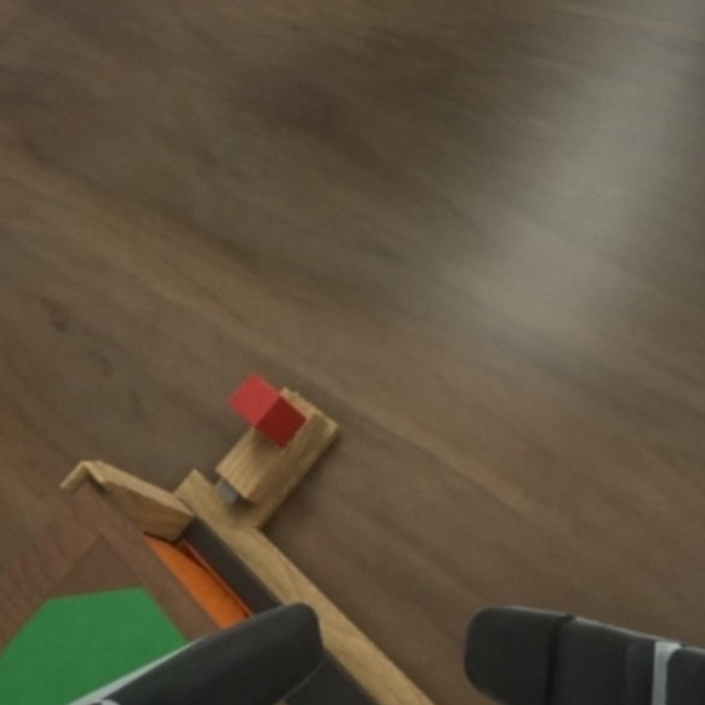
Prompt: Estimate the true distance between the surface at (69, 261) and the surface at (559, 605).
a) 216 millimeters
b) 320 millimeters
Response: b) 320 millimeters

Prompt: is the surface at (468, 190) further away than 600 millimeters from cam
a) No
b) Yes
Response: a) No

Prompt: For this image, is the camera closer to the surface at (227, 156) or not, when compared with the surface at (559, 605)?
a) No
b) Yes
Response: a) No

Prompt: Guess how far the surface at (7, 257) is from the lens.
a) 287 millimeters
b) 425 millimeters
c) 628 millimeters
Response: b) 425 millimeters

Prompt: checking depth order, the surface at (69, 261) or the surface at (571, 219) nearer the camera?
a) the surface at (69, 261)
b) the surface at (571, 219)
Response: b) the surface at (571, 219)

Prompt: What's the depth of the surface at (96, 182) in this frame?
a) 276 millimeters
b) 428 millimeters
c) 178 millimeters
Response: b) 428 millimeters

